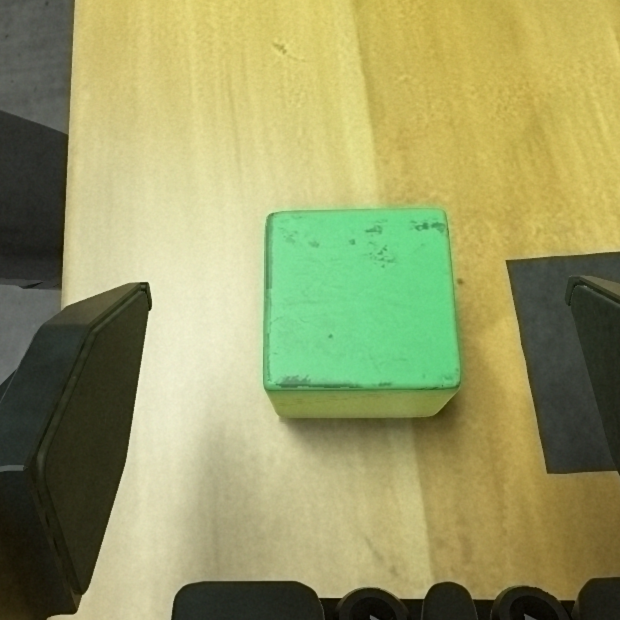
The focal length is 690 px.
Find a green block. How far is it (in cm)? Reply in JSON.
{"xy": [375, 346], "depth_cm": 14.1}
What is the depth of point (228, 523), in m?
0.169
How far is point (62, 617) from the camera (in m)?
0.164
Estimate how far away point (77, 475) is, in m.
0.089
